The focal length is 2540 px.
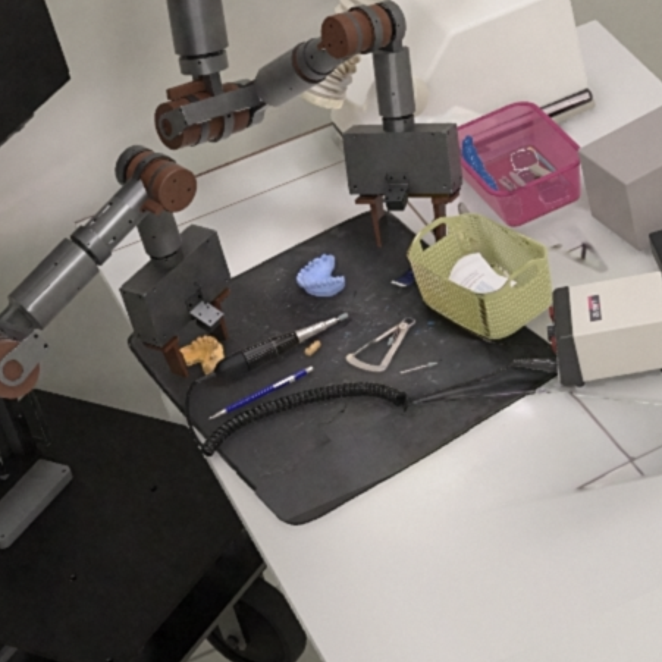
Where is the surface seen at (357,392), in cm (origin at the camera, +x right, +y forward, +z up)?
(3.3, 314.9, -7.6)

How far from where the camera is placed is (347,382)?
3187 millimetres

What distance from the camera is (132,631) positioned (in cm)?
348.0

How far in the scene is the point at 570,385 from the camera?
3069 millimetres

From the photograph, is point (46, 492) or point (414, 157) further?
point (46, 492)

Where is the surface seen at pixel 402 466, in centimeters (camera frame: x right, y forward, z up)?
(8.6, 303.3, -16.1)

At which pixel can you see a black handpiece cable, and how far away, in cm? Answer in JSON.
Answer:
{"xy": [306, 399], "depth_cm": 317.3}

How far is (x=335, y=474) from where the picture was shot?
10.006 ft

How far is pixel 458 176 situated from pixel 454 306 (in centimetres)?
19.2

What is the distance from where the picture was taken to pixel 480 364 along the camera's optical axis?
10.338ft

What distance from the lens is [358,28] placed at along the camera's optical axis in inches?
125.15

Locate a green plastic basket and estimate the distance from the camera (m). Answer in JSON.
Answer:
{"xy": [468, 239], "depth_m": 3.288}

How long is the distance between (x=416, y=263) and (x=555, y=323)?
237 mm

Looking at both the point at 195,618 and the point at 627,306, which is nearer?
the point at 627,306

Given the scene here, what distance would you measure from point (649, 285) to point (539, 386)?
18.2 centimetres

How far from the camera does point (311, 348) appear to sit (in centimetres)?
324.8

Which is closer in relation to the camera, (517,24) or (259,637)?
(517,24)

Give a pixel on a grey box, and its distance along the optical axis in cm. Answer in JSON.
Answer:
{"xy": [658, 172], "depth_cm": 321.5}

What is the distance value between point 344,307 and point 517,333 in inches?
10.06

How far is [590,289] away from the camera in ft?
10.127
